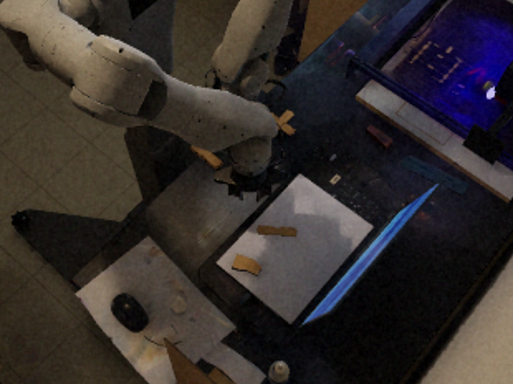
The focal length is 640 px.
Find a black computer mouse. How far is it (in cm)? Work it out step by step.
Position in the image: (139, 316)
Edge pixels: (115, 298), (144, 327)
Apparent size = sqrt((144 - 115)**2 + (327 - 298)**2) = 41 px
Actual size ~ 9.0 cm
Depth = focal length * actual size / apparent size = 640 * 9.0 / 41 = 140.5 cm
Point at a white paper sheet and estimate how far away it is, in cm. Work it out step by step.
Position in the image: (313, 247)
Edge pixels: (253, 294), (334, 198)
Apparent size = sqrt((334 - 253)**2 + (294 - 198)**2) = 126 px
Actual size ~ 29.5 cm
Depth = focal length * actual size / apparent size = 640 * 29.5 / 126 = 149.8 cm
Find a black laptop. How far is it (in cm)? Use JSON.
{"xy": [383, 212], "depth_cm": 145.9}
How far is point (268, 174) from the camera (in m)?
1.323
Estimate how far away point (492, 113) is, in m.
1.595
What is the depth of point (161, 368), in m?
1.333
